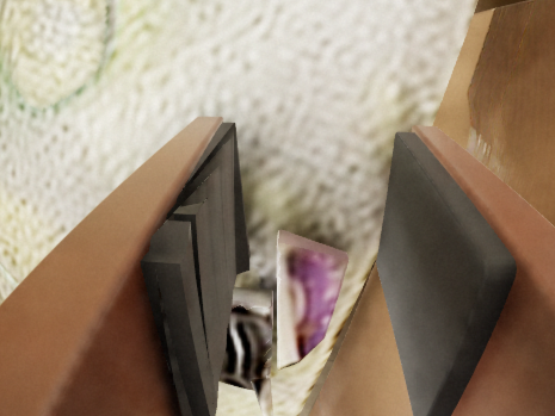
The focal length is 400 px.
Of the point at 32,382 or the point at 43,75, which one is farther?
the point at 43,75

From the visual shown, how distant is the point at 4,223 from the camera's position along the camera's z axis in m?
0.076

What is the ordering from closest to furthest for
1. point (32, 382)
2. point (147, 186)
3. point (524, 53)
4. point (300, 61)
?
point (32, 382) → point (147, 186) → point (300, 61) → point (524, 53)

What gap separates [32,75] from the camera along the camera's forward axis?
0.064 m

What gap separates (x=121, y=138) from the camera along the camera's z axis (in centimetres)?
6.8

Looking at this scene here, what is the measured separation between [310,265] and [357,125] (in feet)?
0.082

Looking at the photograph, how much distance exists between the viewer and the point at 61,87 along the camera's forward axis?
0.065 meters

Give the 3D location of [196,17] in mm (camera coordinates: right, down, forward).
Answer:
(-14, -31, 60)

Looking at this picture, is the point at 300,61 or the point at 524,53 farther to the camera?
the point at 524,53

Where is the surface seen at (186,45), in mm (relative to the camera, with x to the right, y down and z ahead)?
(-15, -27, 62)

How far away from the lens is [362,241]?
7.3 centimetres

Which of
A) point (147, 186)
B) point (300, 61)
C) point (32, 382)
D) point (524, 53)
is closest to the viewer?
point (32, 382)

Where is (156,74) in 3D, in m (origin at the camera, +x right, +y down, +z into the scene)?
(-0.021, -0.023, 0.064)

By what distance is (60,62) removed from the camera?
0.063m

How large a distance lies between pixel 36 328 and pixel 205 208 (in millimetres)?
21

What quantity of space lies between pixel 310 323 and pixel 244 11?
0.056 meters

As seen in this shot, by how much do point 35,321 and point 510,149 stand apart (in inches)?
21.32

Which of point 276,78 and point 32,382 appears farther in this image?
point 276,78

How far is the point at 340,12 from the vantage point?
0.059m

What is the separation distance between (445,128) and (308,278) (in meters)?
0.702

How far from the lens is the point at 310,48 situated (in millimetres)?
61

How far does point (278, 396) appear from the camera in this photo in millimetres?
87
